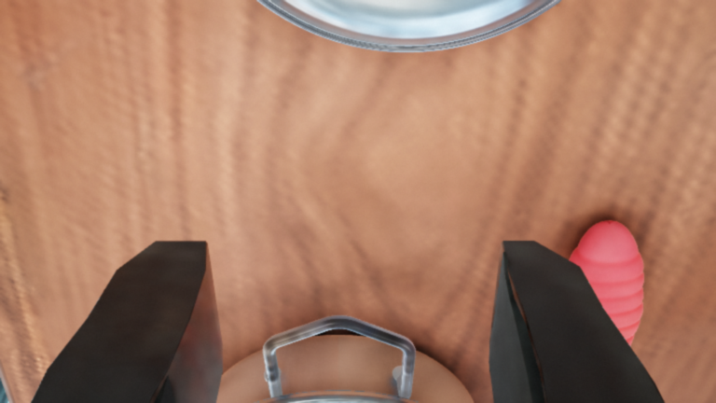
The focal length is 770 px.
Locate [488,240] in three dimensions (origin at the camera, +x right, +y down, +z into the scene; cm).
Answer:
(3.4, 1.0, 20.2)

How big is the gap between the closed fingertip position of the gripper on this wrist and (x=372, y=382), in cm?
8.5

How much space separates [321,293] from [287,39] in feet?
0.253

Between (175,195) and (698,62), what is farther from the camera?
(175,195)

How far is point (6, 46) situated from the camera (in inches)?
6.56

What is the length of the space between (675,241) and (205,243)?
0.136 m

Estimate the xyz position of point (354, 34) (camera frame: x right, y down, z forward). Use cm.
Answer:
(-0.1, -3.5, 16.0)

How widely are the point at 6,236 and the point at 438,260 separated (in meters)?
0.113

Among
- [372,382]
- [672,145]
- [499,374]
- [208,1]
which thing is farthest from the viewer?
[372,382]

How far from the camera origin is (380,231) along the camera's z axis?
0.657 ft

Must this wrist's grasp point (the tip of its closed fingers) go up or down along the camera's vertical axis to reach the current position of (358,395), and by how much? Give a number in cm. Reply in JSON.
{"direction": "down", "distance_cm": 3.3}

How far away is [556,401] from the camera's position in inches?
3.63

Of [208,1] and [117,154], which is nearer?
[208,1]

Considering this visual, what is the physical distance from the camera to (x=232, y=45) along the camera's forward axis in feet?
0.548

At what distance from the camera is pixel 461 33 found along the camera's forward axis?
0.521 ft

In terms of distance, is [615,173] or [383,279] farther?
[383,279]

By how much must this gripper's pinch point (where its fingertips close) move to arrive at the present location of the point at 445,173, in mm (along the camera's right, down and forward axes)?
(22, -22, 61)

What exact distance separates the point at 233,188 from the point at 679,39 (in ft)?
0.354

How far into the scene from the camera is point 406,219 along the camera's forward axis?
0.649 feet

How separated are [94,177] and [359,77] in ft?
0.230

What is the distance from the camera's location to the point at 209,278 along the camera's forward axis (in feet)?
0.391

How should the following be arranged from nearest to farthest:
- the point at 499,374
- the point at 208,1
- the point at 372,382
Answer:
the point at 499,374 < the point at 208,1 < the point at 372,382

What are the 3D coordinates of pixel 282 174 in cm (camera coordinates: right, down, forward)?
(-1.9, -0.6, 18.9)

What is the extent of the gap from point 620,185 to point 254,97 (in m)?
0.092

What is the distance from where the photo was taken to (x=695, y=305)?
0.218 m

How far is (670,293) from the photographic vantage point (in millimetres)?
215

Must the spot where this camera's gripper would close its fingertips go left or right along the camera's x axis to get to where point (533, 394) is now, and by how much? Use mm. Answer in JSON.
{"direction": "right", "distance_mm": 22}
